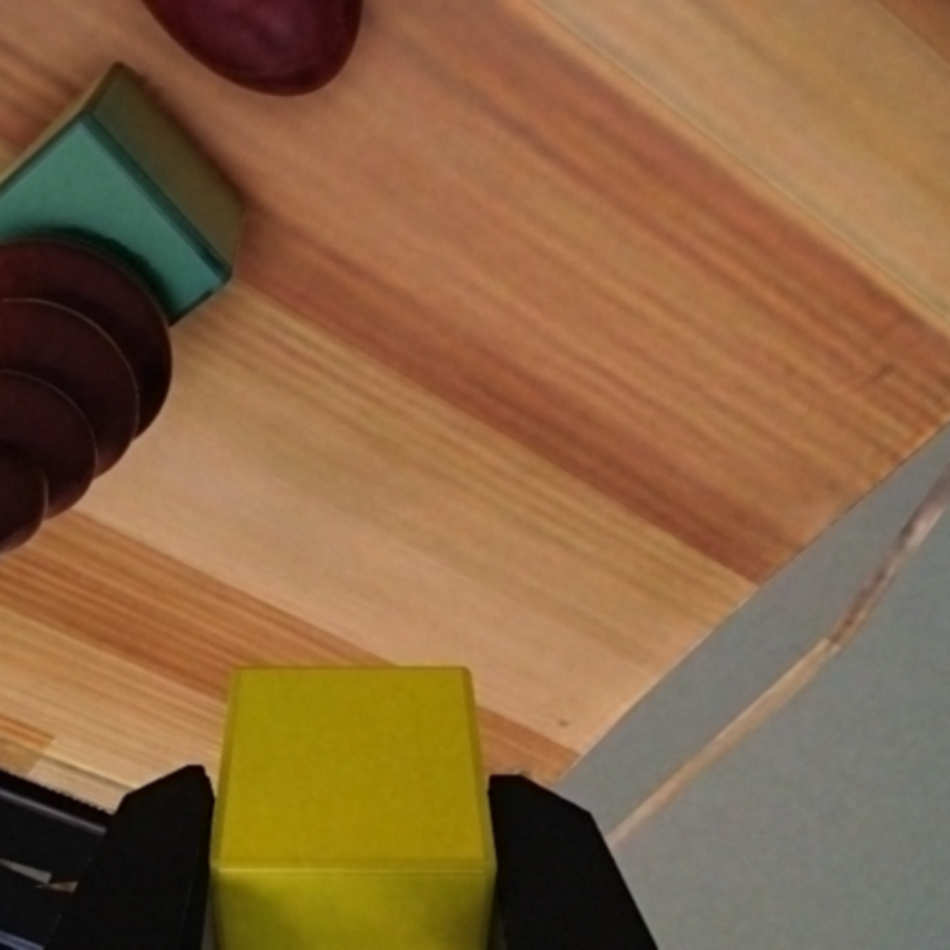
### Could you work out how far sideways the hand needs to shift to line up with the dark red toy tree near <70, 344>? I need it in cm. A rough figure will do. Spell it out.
left three centimetres

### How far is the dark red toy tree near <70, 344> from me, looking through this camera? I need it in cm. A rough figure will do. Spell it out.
thirteen centimetres

